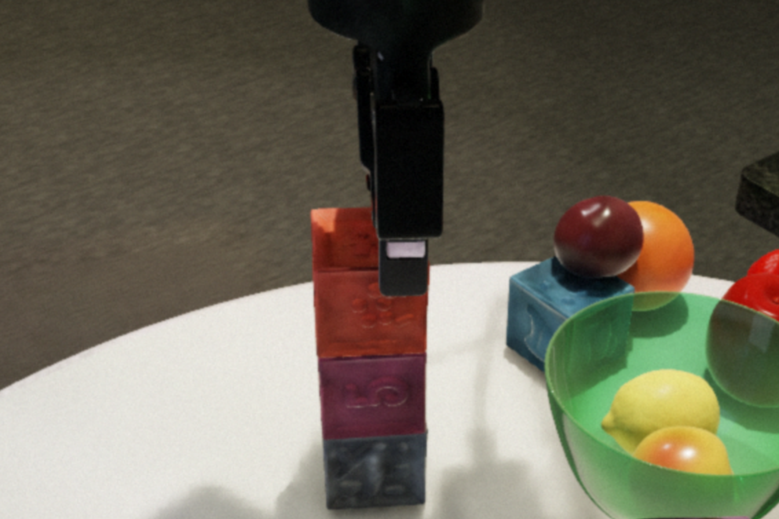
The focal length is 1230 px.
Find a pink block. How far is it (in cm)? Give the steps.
Pixel: (364, 390)
Edge pixels: (319, 398), (426, 393)
Span in pixels = sqrt((426 - 319)^2 + (398 - 393)^2) = 107 px
True span ≈ 5.3 cm
Depth = focal length * true span / span in pixels = 1230 * 5.3 / 107 = 60.9 cm
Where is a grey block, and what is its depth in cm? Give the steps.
Pixel: (402, 460)
Edge pixels: (325, 472), (426, 465)
Span in pixels = sqrt((426 - 325)^2 + (472 - 465)^2) = 101 px
True span ≈ 5.3 cm
Depth = focal length * true span / span in pixels = 1230 * 5.3 / 101 = 64.5 cm
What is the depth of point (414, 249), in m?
0.525
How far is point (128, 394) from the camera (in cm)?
73.5
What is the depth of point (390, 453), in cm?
65.1
